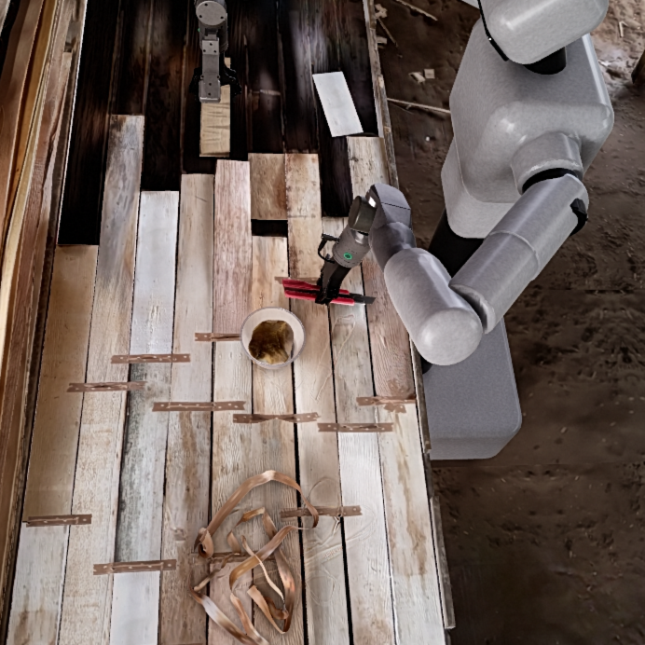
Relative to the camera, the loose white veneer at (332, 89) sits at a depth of 6 feet.
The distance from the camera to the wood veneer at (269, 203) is 5 feet.
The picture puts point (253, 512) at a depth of 4 feet.
